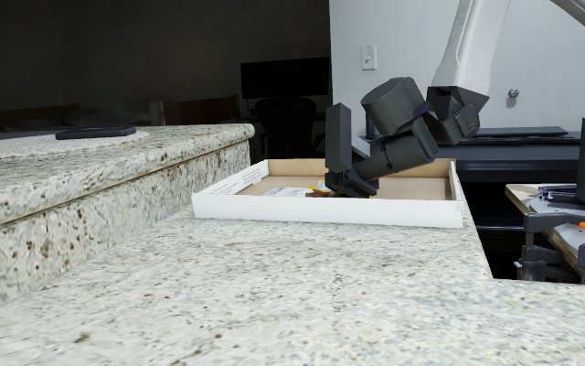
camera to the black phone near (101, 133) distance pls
around 87.5 centimetres

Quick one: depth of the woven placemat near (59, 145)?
around 77.3 centimetres

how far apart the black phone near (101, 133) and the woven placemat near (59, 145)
around 11.1 centimetres

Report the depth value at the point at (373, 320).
around 38.1 centimetres

